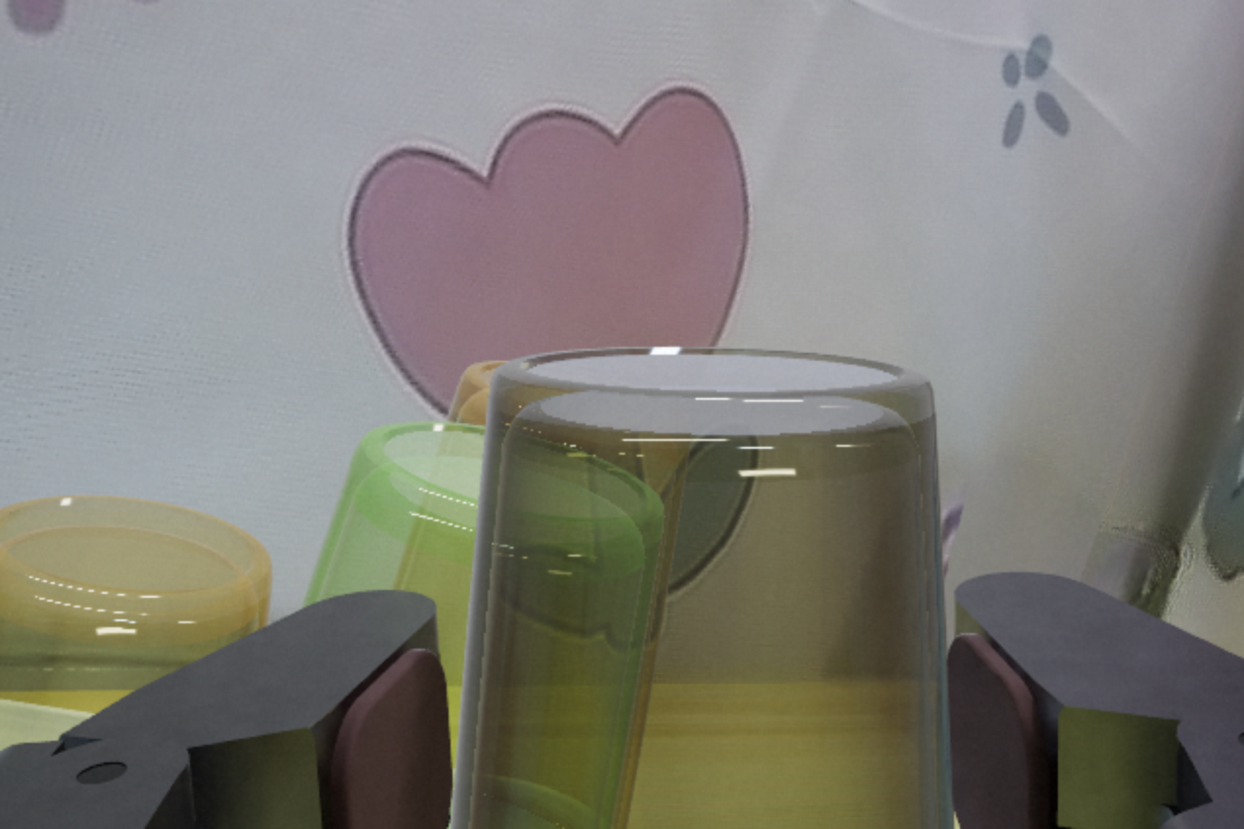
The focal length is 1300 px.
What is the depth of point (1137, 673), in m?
0.159
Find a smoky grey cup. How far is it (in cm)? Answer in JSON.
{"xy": [784, 700], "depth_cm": 15.9}
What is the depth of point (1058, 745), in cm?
15.2
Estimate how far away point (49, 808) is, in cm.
13.2
